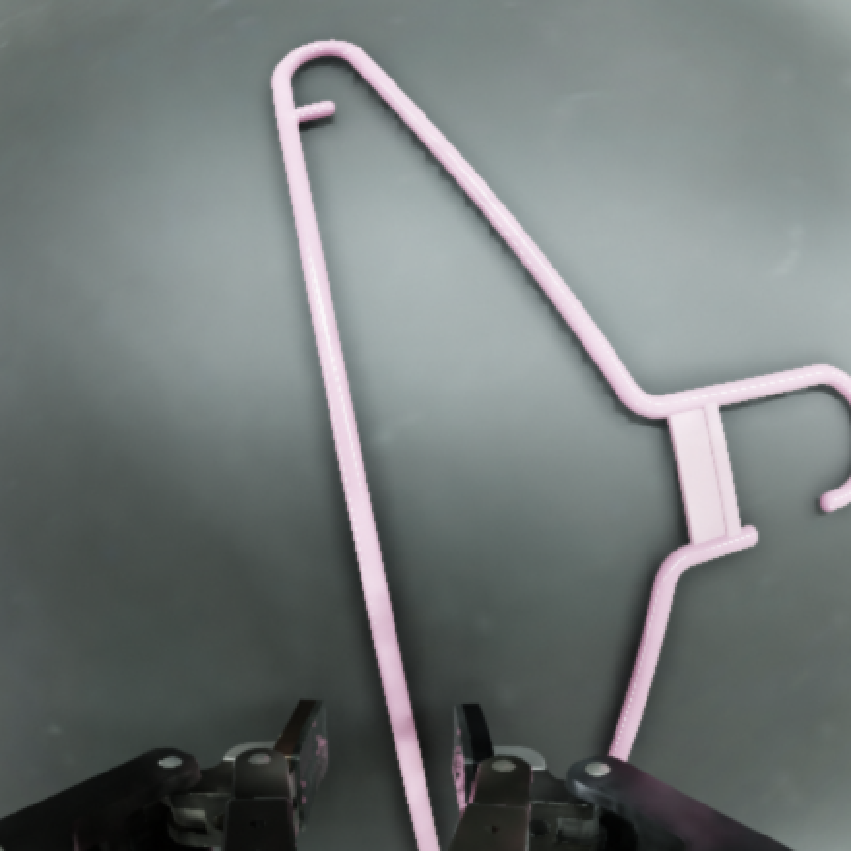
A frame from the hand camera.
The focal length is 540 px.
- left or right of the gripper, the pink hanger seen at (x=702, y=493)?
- Right
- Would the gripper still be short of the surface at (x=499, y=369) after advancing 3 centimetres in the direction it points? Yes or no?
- No
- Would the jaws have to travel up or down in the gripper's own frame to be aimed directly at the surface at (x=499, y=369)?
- Up
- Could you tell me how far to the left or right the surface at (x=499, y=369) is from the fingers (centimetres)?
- Right: 3.3 centimetres
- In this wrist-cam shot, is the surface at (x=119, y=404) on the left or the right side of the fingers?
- Left
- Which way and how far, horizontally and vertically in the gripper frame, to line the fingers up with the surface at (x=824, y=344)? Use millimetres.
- Right: 166 millimetres; up: 125 millimetres
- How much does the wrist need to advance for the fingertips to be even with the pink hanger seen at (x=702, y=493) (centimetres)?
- 0.7 centimetres
